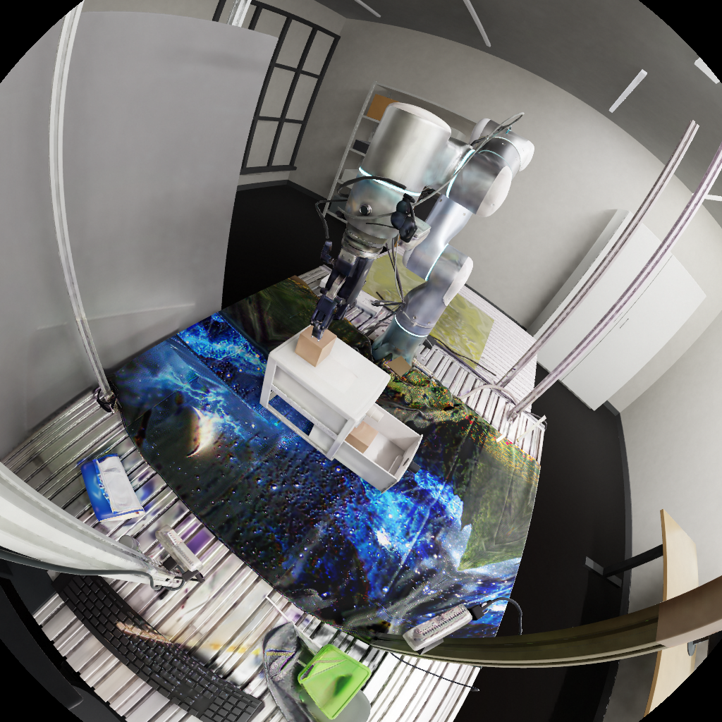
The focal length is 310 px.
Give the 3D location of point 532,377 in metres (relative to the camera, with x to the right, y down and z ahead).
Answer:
(0.966, 0.093, 1.585)

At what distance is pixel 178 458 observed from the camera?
0.605 metres

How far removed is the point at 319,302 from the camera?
52.3 cm

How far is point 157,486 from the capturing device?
0.545 metres

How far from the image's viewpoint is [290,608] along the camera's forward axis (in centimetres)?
48.3

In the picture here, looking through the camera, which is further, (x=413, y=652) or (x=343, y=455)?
(x=343, y=455)

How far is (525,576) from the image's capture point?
4.595ft

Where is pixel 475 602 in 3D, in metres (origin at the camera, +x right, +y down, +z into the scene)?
(0.290, 0.611, 0.592)

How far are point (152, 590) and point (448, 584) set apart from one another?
2.175ft

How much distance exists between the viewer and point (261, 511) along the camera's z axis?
1.985 ft

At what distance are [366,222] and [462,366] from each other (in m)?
0.921

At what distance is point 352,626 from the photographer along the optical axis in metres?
0.482

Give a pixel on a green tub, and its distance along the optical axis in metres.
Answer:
(322,685), 0.337 metres

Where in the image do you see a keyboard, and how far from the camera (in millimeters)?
(126, 623), 314 millimeters

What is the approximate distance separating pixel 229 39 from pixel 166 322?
0.743 metres

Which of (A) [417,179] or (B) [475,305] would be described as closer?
(A) [417,179]

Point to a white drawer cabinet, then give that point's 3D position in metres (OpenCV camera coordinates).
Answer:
(338, 395), at (-0.047, 0.072, 0.644)

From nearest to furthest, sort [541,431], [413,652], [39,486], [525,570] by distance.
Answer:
[413,652], [39,486], [541,431], [525,570]

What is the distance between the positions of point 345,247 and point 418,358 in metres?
0.712

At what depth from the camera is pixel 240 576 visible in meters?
0.494
